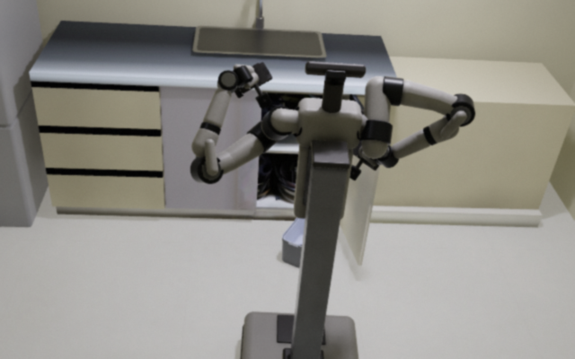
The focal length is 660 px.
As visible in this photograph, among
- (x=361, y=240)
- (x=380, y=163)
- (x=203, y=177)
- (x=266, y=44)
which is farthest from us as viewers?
(x=266, y=44)

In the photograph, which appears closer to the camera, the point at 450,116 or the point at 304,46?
the point at 450,116

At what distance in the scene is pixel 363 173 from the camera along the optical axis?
10.041 ft

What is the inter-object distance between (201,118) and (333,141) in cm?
130.9

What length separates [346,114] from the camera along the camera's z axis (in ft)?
6.601

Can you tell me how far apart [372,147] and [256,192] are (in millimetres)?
1518

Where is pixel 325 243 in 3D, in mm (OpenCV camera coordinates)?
(122, 205, 2108)

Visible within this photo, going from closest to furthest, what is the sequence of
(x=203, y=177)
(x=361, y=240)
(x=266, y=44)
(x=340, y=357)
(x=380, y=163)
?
(x=203, y=177) → (x=380, y=163) → (x=340, y=357) → (x=361, y=240) → (x=266, y=44)

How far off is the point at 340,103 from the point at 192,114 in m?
1.331

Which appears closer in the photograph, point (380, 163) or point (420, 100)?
point (420, 100)

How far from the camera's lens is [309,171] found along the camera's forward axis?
6.856ft

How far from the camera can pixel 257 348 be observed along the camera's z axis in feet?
8.705

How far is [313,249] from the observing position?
2.121 meters

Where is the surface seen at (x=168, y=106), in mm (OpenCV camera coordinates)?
(-566, -348, 3148)

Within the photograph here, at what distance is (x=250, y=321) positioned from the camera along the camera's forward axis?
2770 millimetres

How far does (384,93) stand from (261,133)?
40.5cm

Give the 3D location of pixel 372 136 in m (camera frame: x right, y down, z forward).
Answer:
(0.258, -0.130, 2.012)

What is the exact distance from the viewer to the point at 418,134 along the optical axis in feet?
7.001

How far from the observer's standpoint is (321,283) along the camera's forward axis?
2.209m

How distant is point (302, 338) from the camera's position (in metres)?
2.369

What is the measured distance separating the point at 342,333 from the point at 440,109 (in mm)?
1133

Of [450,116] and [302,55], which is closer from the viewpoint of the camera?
[450,116]

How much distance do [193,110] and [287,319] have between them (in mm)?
1092
